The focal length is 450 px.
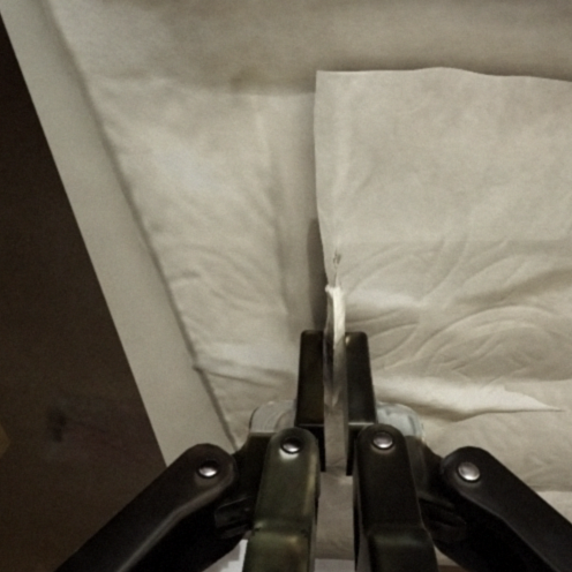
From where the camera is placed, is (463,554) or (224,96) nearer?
(463,554)

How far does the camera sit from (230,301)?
0.523 feet

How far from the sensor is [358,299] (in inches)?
5.22

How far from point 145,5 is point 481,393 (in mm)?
158

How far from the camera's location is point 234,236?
5.69 inches

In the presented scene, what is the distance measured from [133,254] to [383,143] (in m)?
0.092

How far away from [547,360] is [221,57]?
0.140 meters

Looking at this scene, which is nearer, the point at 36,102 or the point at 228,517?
the point at 228,517

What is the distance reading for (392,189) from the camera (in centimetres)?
11.3

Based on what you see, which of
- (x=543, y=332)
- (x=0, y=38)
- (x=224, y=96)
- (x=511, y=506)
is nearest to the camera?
(x=511, y=506)

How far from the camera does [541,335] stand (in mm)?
144

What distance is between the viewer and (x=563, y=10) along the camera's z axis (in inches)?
3.71

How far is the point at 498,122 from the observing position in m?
0.105

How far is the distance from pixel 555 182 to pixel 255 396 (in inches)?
5.20

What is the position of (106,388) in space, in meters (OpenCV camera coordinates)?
(-0.529, 0.305, 1.365)

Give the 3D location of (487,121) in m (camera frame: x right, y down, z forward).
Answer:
(0.048, -0.039, 0.105)

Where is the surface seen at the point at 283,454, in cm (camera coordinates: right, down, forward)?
(-0.1, 3.7, 9.8)

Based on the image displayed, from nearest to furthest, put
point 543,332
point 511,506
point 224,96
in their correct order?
point 511,506 → point 224,96 → point 543,332

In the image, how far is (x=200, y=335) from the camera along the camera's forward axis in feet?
0.561

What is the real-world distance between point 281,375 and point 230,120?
0.097 meters

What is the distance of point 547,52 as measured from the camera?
10.2 centimetres

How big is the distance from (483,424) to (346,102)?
13.9 centimetres

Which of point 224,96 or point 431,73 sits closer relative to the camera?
point 431,73
